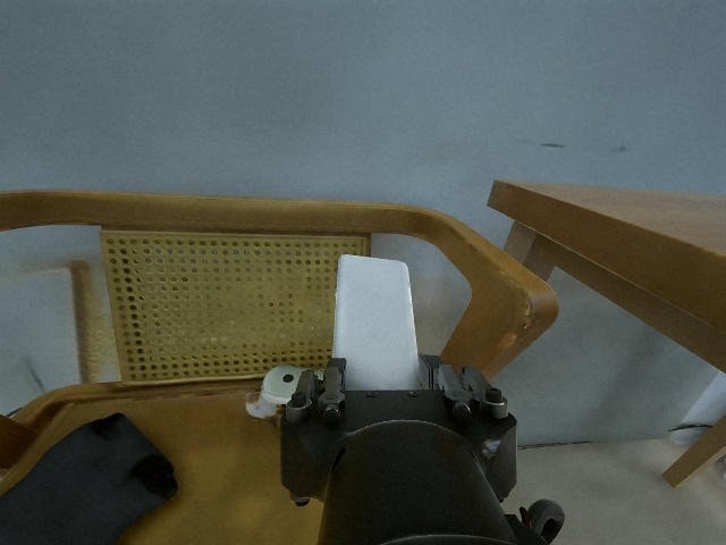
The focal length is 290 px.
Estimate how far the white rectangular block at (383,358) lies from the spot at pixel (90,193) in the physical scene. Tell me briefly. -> ~386 millimetres
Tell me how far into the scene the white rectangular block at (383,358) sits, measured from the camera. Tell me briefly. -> Roughly 195 millimetres from the viewpoint.
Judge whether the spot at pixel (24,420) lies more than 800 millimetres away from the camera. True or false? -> false
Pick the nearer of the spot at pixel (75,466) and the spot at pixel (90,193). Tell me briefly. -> The spot at pixel (75,466), by the look of it.
